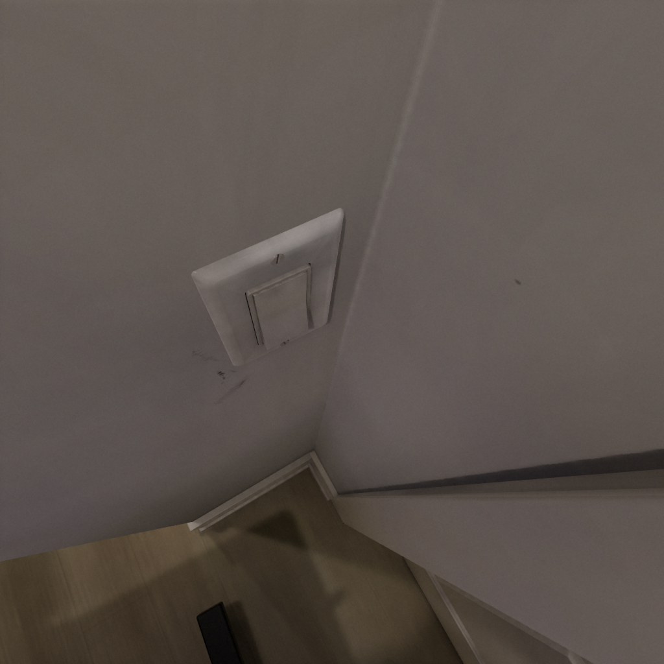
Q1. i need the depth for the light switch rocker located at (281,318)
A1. 224 millimeters.

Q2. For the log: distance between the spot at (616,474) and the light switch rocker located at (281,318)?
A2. 160 millimeters.

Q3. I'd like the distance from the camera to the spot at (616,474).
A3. 137 millimeters.

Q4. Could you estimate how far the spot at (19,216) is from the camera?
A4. 103 millimeters.

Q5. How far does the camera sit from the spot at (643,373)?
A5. 111 millimeters.

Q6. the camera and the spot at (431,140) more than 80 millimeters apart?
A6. Yes.

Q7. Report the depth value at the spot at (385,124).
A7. 147 millimeters.

